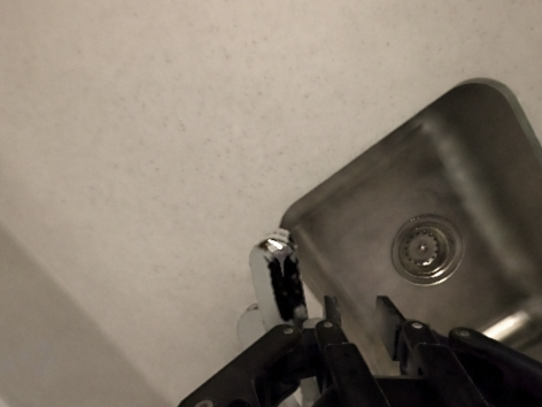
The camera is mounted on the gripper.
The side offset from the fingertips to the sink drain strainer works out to 0.18m to the right.
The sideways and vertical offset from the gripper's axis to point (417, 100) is 0.07m to the right and 0.15m up.
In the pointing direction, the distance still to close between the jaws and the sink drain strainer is 0.28m.
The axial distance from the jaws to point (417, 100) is 0.11m.
